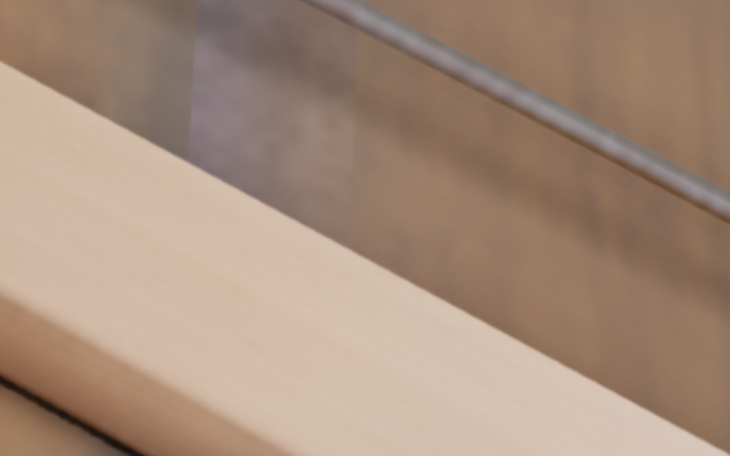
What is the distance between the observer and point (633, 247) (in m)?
0.629

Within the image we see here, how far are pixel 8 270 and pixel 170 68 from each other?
59mm

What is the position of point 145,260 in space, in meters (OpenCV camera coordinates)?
(-0.021, 0.003, 0.586)

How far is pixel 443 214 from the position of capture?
626 mm

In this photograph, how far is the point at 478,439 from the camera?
0.576m

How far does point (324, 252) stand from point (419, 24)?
2.58 inches

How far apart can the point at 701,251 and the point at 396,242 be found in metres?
0.034

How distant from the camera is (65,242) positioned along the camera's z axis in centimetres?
58.6

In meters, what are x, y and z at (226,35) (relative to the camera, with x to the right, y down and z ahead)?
(-0.015, -0.020, 0.641)

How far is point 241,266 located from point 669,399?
0.165 ft

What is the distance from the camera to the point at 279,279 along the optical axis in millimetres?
587

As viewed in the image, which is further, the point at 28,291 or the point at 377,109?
the point at 377,109

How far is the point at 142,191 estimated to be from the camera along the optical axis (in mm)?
593

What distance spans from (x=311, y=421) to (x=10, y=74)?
54 mm

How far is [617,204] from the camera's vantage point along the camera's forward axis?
634mm

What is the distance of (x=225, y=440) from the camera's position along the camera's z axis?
0.575 metres

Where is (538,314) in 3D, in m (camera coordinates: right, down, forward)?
(0.018, 0.009, 0.616)

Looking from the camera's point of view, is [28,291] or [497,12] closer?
[28,291]

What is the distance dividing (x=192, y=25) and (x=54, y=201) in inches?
2.23

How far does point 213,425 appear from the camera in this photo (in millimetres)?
575
